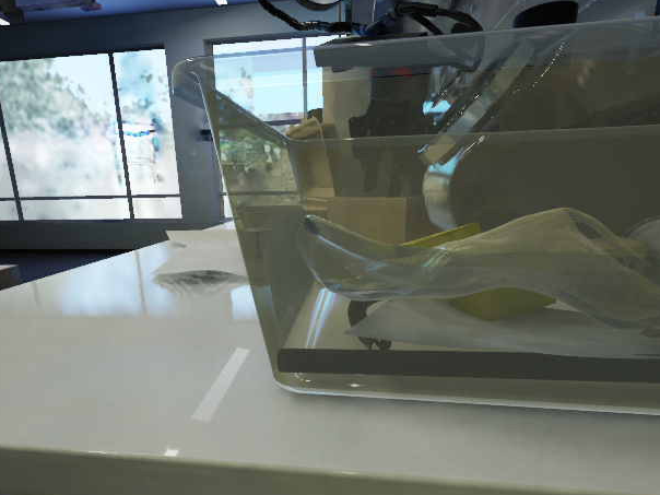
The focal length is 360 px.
How far from the camera would you say pixel (237, 483) is, in centimeters? Answer: Approximately 10.1 cm.
From the viewpoint of this shot, is the clear plastic bin at (491, 219) under 7 cm away? Return a boolean. Answer: False
Judging from the image, how far is the clear plastic bin at (491, 219) from pixel (82, 388), in centimeters? Answer: Approximately 16.8 cm.
What's the depth of pixel (82, 388) in this frame, in centimeters? Answer: Approximately 13.8 cm.
Of pixel (568, 475) and pixel (178, 367), which sits deeper in the scene? Answer: Pixel (178, 367).
How long would a straight line from pixel (237, 483) to pixel (487, 456) be, in centimeters? Answer: Approximately 7.6 cm.
How far apart are pixel (178, 367) and pixel (290, 437) in real space, point to point, in centimeters? Answer: Approximately 7.2 cm.
